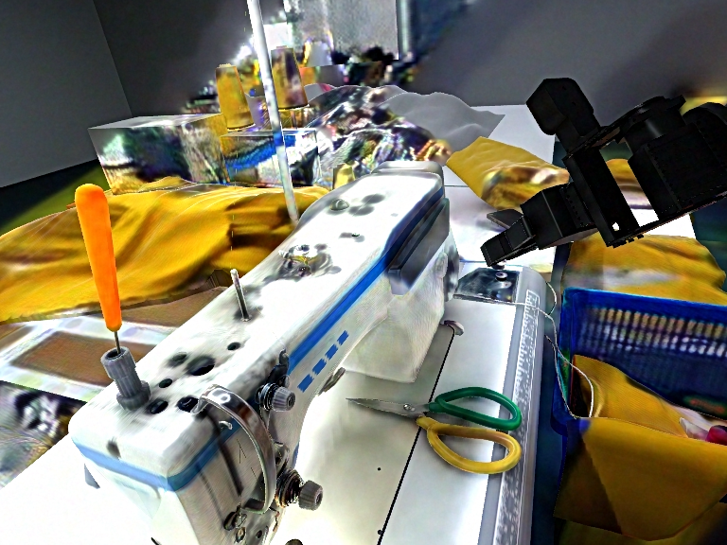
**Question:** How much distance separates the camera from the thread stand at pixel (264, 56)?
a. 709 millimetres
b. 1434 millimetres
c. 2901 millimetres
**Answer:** a

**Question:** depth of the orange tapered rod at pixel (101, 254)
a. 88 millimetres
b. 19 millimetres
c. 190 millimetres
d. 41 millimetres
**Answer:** c

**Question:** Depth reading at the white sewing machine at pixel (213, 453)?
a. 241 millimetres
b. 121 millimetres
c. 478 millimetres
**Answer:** a

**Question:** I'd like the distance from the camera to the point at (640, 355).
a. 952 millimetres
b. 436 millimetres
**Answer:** a

